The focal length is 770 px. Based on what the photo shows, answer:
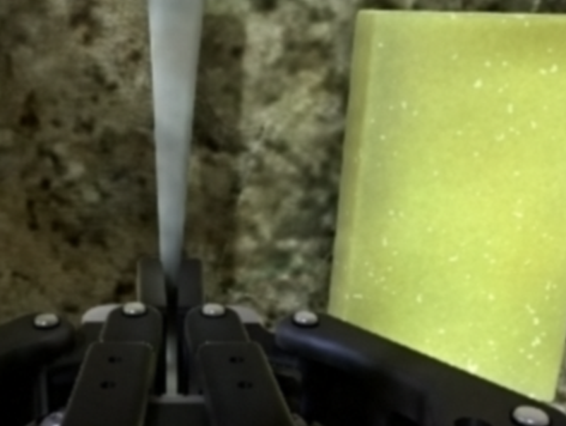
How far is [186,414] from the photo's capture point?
0.128 metres

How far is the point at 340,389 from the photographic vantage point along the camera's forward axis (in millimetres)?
167

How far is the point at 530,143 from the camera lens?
0.227 metres

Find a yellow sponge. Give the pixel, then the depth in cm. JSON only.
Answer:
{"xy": [484, 127], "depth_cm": 22.4}

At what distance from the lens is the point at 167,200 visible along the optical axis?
0.196m

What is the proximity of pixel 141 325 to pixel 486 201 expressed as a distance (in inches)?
4.57

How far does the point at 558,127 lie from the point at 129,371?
0.149 metres

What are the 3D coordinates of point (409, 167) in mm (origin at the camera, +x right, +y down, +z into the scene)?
(34, -12, 223)

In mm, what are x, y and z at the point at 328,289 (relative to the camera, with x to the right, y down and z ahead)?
(14, 24, 253)

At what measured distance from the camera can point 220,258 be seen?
0.799ft

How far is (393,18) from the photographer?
211 mm

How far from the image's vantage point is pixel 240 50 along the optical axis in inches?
8.92

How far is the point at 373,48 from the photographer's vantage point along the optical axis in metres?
0.213
